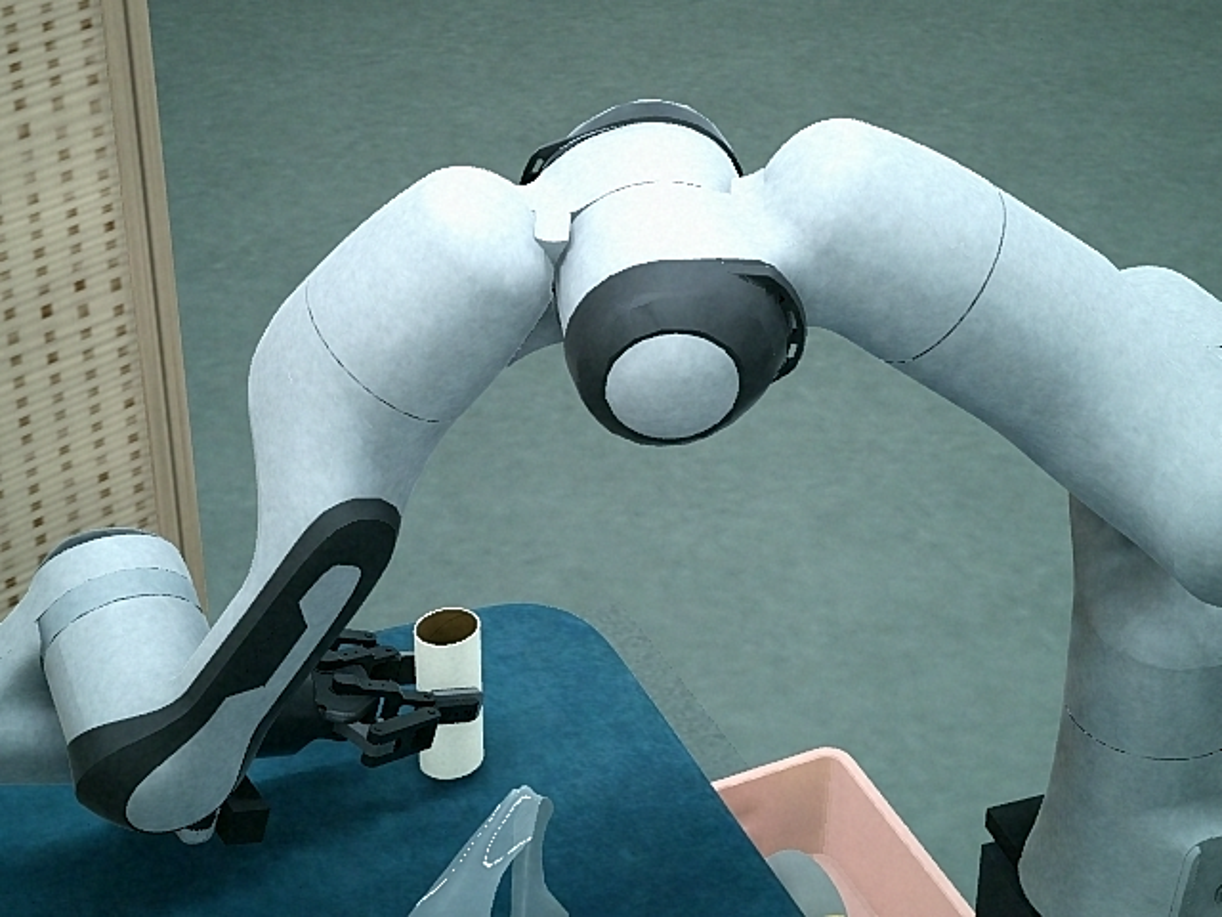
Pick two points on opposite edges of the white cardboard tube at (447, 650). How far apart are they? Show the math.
Actual size ≈ 5.5 cm
Edge pixels: (447, 607), (447, 689)
Apparent size = 689 − 607 = 82 px
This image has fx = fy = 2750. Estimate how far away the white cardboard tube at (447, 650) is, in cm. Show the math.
Distance = focal length × actual size ÷ apparent size = 2750 × 5.5 ÷ 82 = 184.5 cm
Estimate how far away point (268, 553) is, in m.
1.460
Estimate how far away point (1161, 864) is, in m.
1.634
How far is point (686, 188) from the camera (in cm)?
141.5
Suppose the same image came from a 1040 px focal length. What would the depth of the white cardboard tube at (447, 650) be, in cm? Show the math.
Distance = focal length × actual size ÷ apparent size = 1040 × 5.5 ÷ 82 = 69.8 cm
